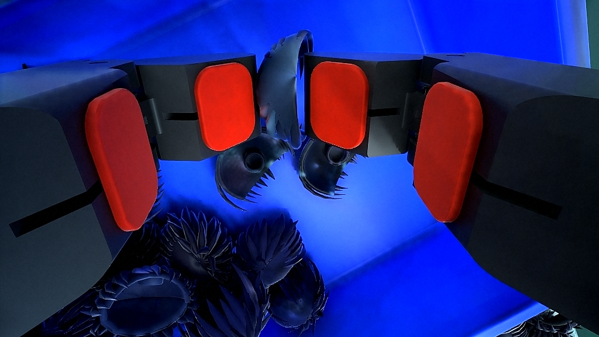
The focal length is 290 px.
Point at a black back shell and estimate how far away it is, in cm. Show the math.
Location: (284, 103)
Edge pixels: (278, 139), (286, 36)
Span in pixels = √((286 - 278)² + (139 - 36)²) = 103 px
Actual span ≈ 4.6 cm
Distance from the camera = focal length · actual span / span in pixels = 290 · 4.6 / 103 = 13.0 cm
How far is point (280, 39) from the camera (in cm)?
13.1
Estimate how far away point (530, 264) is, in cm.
5.9
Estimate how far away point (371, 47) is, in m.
0.204
